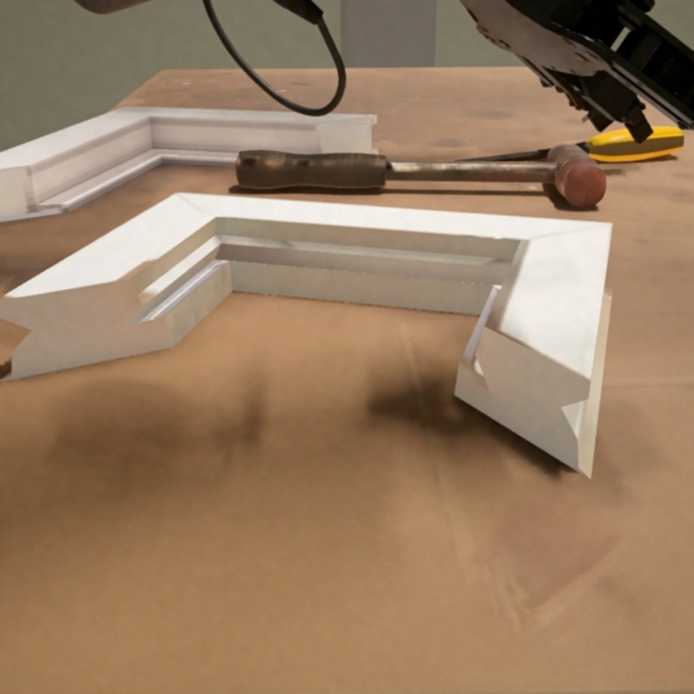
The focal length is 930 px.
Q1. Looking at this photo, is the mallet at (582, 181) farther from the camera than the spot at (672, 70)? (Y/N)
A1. Y

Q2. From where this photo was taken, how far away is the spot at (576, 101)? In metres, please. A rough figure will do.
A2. 0.80 m, roughly.

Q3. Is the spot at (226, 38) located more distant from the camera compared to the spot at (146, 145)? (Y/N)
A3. N

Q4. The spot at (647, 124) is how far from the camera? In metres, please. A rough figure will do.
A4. It's roughly 0.75 m from the lens.

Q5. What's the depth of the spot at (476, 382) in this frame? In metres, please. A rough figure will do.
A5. Depth: 0.38 m.

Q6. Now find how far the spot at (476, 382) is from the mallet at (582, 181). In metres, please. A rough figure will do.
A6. Around 0.31 m.

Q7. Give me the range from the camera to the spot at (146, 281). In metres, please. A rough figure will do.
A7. Its depth is about 0.44 m.

